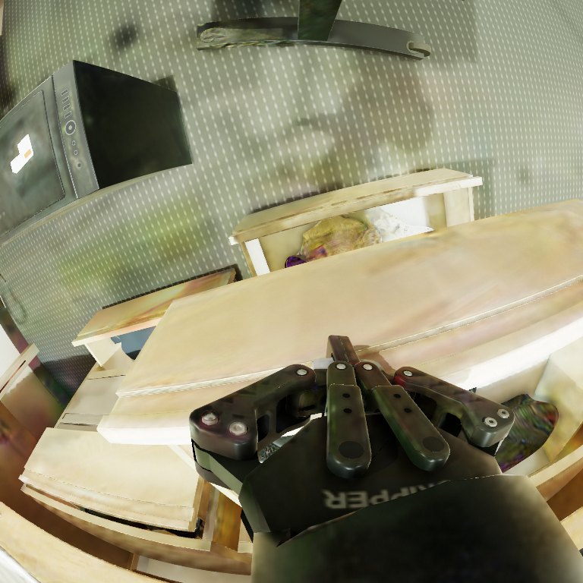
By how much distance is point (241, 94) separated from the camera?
0.648 metres

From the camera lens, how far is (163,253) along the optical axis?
88.0cm

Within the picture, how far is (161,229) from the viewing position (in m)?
0.839

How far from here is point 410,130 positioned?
687mm

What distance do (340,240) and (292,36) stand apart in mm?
588

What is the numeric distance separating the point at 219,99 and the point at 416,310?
777 mm

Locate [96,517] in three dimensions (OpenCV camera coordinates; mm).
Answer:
(-392, 453, 343)

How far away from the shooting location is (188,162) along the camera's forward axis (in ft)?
2.294

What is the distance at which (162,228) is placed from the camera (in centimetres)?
83.6

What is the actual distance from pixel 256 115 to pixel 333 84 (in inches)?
9.18

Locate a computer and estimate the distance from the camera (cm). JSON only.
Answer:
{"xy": [140, 137], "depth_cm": 45.3}

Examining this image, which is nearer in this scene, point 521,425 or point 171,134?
point 521,425

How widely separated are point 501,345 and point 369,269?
0.482 feet

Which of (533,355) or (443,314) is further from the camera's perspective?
(443,314)

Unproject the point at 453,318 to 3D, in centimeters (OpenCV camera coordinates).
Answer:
(10.8, 1.8, 16.8)

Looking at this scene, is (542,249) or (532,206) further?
(532,206)

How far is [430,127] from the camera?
2.221 ft

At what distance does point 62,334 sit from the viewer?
1067mm
